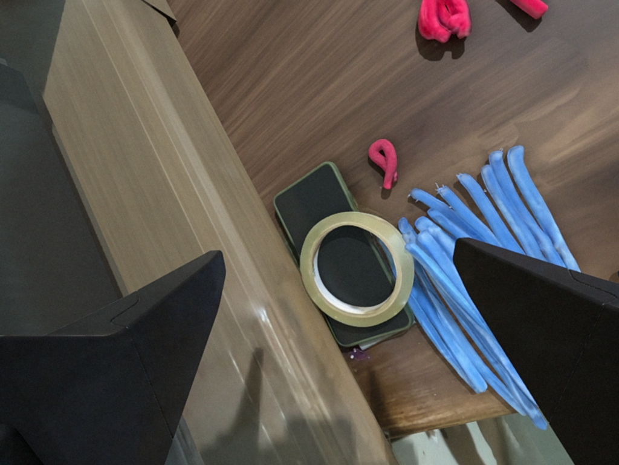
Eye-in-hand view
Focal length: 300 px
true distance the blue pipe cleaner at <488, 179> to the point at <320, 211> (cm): 13.8
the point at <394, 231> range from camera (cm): 24.0
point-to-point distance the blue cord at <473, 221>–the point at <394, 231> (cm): 6.0
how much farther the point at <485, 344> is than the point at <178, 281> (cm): 15.0
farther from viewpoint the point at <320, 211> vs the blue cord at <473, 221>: point at <320, 211>
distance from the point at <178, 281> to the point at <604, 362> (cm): 9.9
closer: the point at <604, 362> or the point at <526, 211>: point at <604, 362>
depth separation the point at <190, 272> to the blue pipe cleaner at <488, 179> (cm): 13.6
